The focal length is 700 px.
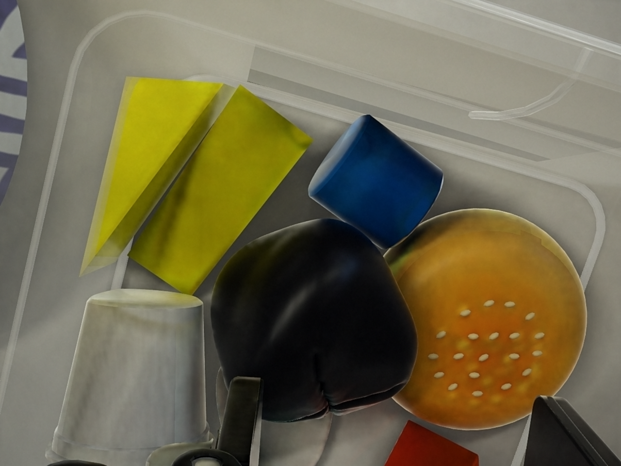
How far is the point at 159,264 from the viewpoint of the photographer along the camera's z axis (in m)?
0.220

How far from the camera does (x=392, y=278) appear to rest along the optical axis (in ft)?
0.622

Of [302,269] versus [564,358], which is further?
[564,358]

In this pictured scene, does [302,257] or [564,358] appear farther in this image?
[564,358]

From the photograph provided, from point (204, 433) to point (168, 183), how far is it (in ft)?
0.248

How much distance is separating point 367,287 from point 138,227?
0.262ft

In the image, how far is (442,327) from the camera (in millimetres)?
210

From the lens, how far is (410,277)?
21.1cm

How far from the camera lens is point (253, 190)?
0.650 ft

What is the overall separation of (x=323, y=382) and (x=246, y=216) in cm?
5.4

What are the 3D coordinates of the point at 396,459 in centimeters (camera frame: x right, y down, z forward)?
(2.9, 7.6, 23.5)

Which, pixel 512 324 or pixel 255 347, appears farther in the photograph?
pixel 512 324

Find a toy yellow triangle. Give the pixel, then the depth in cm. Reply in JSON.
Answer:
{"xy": [160, 150], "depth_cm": 19.0}

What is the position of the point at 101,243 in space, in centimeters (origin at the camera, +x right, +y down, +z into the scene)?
(-5.8, 0.3, 19.5)

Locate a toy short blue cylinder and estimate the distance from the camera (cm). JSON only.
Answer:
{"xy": [370, 190], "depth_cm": 19.5}

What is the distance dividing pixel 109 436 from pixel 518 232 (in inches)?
5.17

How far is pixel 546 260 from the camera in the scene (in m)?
0.212

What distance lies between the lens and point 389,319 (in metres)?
0.184

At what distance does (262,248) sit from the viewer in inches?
7.62

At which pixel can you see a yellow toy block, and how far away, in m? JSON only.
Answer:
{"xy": [185, 255], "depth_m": 0.216}
